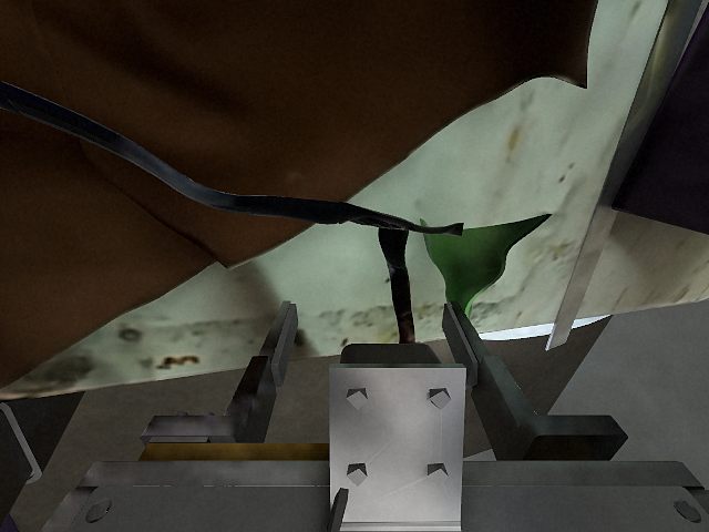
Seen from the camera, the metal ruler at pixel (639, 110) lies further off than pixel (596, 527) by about 168 mm.
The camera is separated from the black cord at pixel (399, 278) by 192 mm.
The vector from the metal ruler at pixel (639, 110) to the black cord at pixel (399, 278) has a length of 241 mm.
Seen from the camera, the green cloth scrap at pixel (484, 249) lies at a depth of 157 mm.
